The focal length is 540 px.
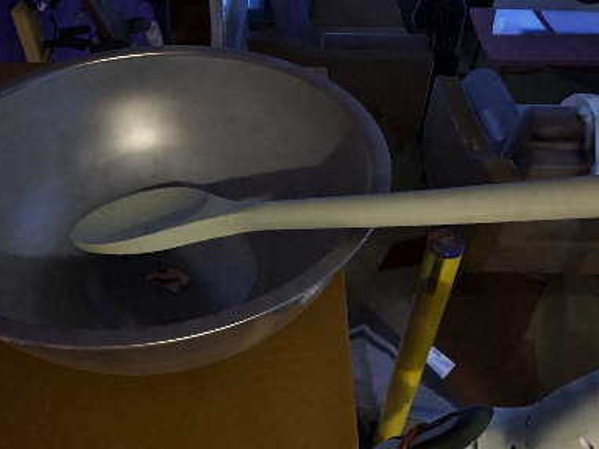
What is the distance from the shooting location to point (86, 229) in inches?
10.56

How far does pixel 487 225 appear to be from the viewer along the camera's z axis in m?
1.875

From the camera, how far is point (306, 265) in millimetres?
256

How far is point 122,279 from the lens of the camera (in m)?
0.266

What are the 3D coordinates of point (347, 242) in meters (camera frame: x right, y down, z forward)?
(0.016, 0.006, 0.186)

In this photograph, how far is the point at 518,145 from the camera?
1823 millimetres

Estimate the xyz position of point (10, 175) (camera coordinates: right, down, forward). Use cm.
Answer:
(-14.3, -2.4, 26.3)

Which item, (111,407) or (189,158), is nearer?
(111,407)

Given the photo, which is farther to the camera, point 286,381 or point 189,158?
point 189,158

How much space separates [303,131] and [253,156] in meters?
0.036

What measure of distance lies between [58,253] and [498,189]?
0.211 m

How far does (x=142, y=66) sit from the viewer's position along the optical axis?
0.961ft

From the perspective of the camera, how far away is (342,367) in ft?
0.779

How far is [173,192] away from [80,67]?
0.083m

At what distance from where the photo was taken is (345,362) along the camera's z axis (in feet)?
0.785

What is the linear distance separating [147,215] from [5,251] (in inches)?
2.62

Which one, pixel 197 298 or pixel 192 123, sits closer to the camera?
pixel 197 298
